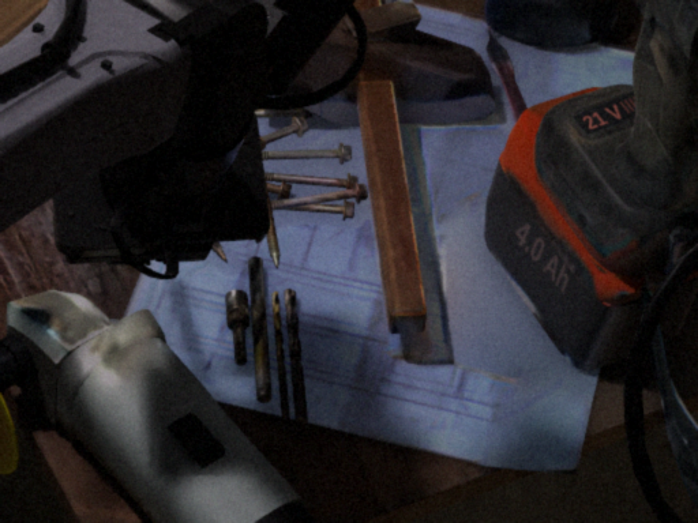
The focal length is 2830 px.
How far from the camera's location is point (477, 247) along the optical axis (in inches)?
63.41

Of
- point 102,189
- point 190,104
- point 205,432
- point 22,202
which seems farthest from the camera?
point 205,432

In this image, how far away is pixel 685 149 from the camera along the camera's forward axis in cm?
143.9

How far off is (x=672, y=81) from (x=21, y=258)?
0.395 metres

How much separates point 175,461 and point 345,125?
30.6 cm

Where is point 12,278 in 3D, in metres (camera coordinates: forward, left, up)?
(1.574, 0.187, -0.009)

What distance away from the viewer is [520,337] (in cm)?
157.2

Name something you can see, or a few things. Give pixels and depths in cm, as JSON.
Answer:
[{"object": "roofing screw", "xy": [322, 180], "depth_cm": 162.1}, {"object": "grey-brown block", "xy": [424, 91], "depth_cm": 164.2}, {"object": "nut driver", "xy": [236, 311], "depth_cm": 155.1}]

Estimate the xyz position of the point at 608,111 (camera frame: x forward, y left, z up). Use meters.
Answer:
(1.505, -0.138, 0.080)

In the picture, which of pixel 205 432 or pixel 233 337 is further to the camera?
pixel 233 337

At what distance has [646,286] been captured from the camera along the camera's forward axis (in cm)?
150.1

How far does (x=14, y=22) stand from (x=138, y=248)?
0.347 meters

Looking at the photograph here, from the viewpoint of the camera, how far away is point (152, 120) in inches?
45.58

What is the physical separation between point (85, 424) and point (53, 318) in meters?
0.058

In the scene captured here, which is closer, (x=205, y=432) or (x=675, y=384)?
(x=205, y=432)

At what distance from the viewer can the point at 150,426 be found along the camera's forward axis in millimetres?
1440

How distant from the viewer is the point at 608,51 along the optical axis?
1.716 m

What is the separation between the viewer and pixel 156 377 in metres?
1.455
